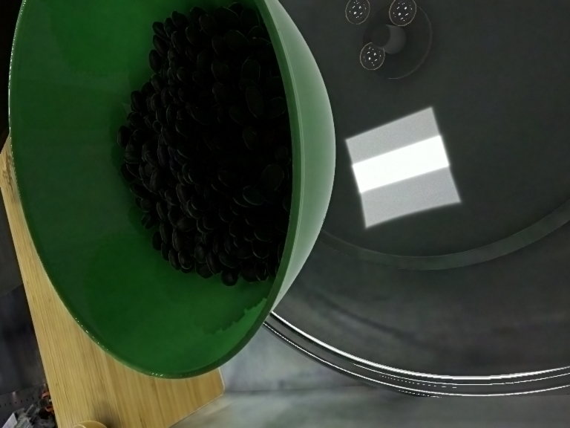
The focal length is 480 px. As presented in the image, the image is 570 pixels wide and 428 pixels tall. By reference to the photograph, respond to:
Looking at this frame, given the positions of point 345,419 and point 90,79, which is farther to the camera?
point 90,79

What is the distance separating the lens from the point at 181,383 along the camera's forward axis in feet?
1.277

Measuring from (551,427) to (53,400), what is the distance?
0.566m

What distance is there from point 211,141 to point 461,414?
126 millimetres

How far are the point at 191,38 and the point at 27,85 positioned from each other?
80 millimetres

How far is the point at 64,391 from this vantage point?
1.760 feet

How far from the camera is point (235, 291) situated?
20.1cm

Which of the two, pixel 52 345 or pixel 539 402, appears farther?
pixel 52 345

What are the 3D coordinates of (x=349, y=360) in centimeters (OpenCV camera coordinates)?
(2.7, 6.0, 19.7)

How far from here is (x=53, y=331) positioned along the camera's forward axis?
0.532 meters

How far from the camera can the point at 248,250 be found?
18.8 centimetres

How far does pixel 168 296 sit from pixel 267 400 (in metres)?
0.069

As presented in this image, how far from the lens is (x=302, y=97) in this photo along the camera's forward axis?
0.122 meters

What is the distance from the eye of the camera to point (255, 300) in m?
0.183

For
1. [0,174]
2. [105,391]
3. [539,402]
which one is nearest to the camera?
[539,402]

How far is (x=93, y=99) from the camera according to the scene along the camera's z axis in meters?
0.223

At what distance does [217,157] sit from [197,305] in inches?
2.64

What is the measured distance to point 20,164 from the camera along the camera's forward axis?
0.703 ft

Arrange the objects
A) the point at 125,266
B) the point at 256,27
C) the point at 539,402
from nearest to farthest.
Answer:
the point at 539,402 < the point at 256,27 < the point at 125,266

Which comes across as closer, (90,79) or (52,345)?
(90,79)

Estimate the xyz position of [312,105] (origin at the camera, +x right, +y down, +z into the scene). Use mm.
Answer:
(7, -29, 129)

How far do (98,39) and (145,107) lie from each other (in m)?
0.034

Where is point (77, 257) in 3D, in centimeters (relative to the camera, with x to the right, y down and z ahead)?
(-9.4, 2.0, 21.8)
